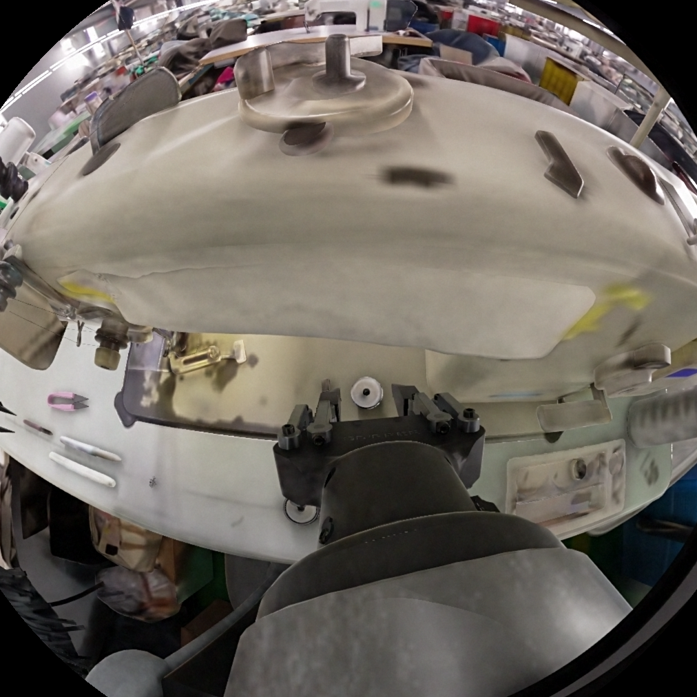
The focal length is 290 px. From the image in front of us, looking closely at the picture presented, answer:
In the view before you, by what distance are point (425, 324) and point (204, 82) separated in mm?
1926

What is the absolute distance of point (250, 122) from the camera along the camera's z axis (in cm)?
5.8

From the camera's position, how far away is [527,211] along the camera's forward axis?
5.3cm

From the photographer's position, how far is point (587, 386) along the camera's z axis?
196 millimetres

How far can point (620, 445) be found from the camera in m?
0.225

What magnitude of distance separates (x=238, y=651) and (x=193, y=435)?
0.262 meters

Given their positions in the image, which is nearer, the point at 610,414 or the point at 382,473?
the point at 382,473

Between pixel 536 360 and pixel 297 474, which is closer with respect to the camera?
pixel 297 474

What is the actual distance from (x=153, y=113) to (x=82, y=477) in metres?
0.387

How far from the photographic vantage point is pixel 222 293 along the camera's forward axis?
87 mm

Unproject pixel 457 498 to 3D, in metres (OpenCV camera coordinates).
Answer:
(0.027, 0.037, 0.061)

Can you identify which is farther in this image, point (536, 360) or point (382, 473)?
point (536, 360)

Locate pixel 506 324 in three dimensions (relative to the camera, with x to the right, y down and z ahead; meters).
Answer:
(0.055, -0.009, 0.092)

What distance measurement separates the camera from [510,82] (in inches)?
30.18

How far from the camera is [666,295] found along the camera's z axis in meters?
0.061

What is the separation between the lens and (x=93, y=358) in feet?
0.903

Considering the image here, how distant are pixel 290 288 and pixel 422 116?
64 mm
